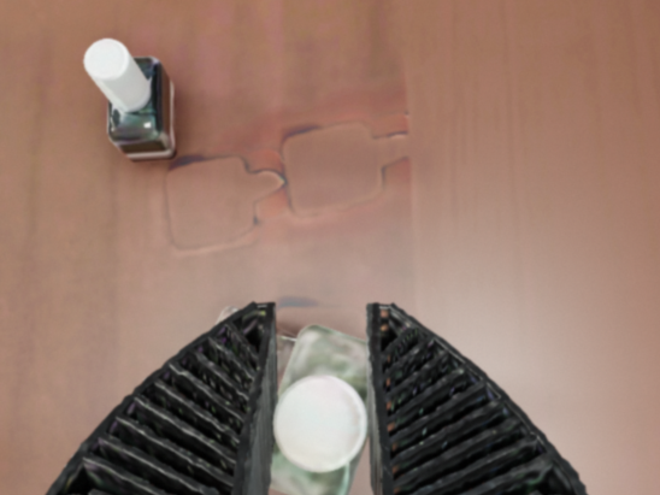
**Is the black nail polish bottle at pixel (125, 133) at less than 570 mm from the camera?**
Yep.

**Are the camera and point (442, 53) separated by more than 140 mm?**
Yep.

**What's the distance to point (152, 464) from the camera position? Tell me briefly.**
Roughly 98 mm from the viewpoint.

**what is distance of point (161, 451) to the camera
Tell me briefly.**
Looks like 102 mm.

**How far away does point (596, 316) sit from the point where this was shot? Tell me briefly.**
Roughly 303 mm.

